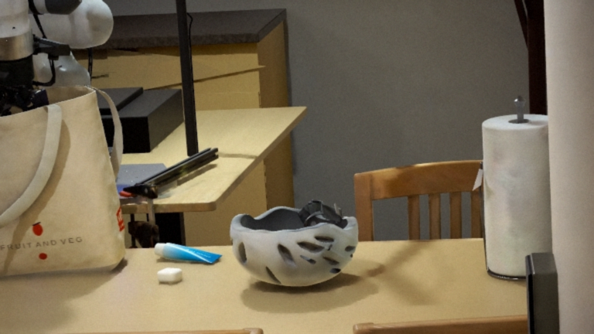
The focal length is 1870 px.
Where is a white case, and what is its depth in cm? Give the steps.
Pixel: (163, 276)
Opposite edges: (157, 275), (182, 275)
Size in the image = 182 − 157 = 25 px
Physical size ≈ 4.8 cm
Depth = focal length × physical size ÷ size in the image = 1870 × 4.8 ÷ 25 = 359.0 cm
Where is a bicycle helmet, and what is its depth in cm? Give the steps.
Pixel: (272, 241)
Opposite edges: (234, 257), (358, 234)
Size in the image = √((358 − 234)² + (257 − 234)²) = 126 px
Physical size ≈ 23.1 cm
Depth = focal length × physical size ÷ size in the image = 1870 × 23.1 ÷ 126 = 342.8 cm
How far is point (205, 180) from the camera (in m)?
4.14
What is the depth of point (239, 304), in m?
3.38
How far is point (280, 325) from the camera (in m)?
3.23
